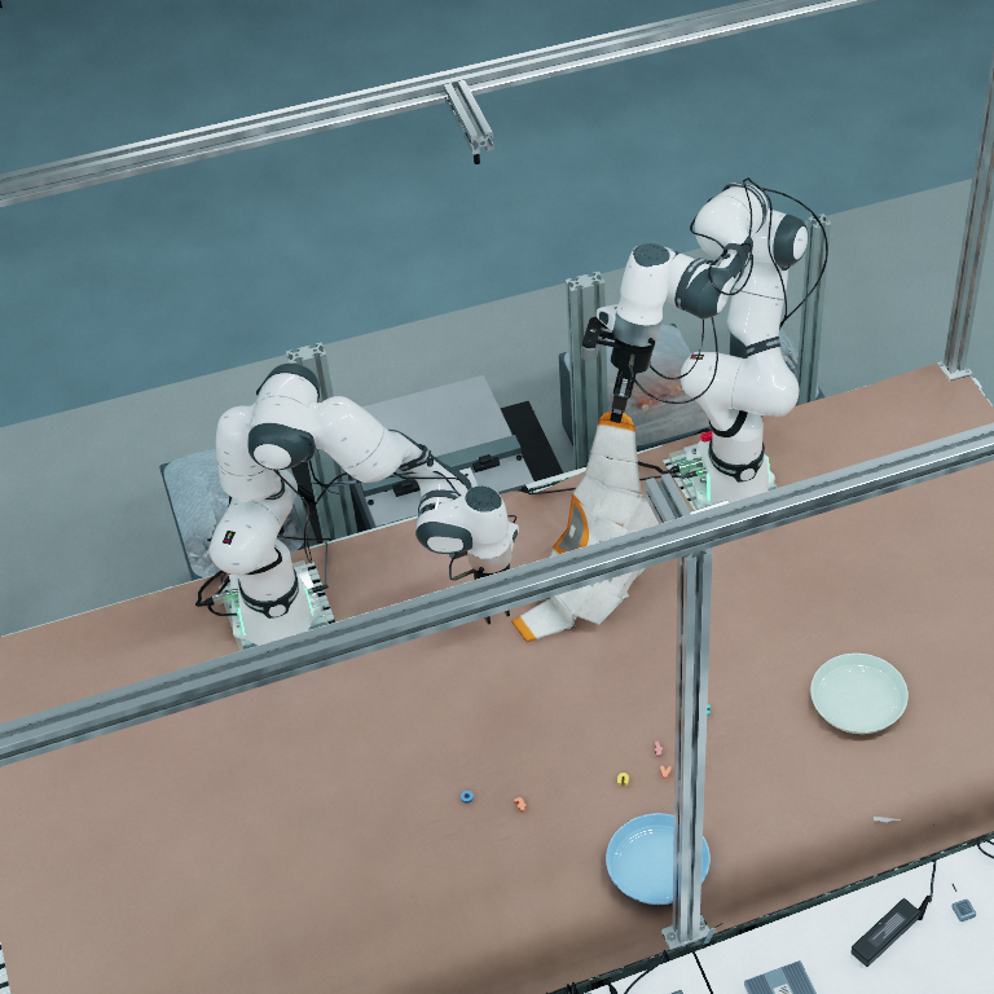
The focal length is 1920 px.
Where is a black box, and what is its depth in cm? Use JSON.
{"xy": [900, 923], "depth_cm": 359.2}
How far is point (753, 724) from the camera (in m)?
3.917
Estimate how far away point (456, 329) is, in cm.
578.1
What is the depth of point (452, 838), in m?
3.735
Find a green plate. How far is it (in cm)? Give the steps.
Location: (880, 691)
Opposite edges: (811, 693), (908, 693)
Apparent size = 908 - 811 = 97 px
Real size: about 19.7 cm
Depth = focal length * real size / apparent size = 1920 * 19.7 / 97 = 389.9 cm
